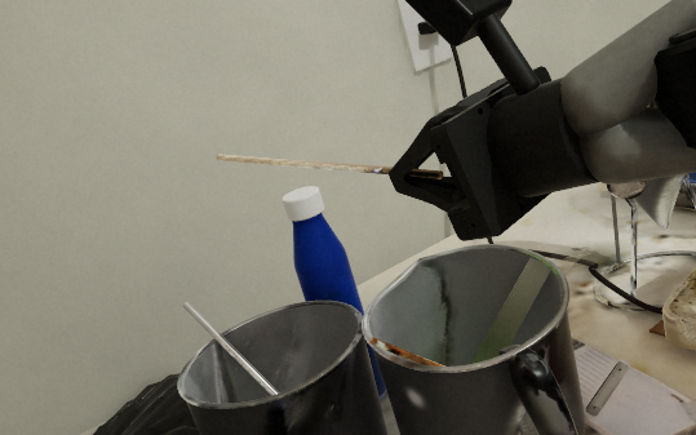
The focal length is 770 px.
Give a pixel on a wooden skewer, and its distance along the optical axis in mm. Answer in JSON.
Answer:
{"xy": [233, 156], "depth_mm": 611}

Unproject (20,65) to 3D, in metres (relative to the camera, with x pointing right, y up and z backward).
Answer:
(-0.361, 0.168, -0.833)

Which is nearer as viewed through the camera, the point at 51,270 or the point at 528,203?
the point at 528,203

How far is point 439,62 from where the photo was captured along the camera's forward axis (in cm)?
112.2

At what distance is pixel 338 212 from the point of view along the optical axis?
1.074m

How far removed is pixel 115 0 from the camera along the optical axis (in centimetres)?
87.5

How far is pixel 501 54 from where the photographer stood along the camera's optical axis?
396 mm

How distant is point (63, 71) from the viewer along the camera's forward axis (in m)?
0.857

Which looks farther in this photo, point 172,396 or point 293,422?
point 172,396

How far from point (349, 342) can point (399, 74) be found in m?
0.497

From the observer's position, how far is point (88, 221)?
2.939 ft

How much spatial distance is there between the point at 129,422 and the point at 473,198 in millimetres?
603

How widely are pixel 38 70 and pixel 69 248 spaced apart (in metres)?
0.206

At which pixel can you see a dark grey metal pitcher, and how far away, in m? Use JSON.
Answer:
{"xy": [447, 307], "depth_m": 0.727}

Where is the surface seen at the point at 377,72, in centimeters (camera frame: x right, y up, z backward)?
(4.2, 20.4, -107.5)

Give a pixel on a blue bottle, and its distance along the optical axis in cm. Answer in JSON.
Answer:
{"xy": [314, 256], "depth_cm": 73.8}

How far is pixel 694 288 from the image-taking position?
0.759 meters

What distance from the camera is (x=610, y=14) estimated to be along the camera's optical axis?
1.301 m

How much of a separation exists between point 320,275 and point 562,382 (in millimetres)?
249

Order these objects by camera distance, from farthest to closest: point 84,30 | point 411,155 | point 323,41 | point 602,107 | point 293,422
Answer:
point 323,41 > point 84,30 > point 293,422 > point 411,155 > point 602,107
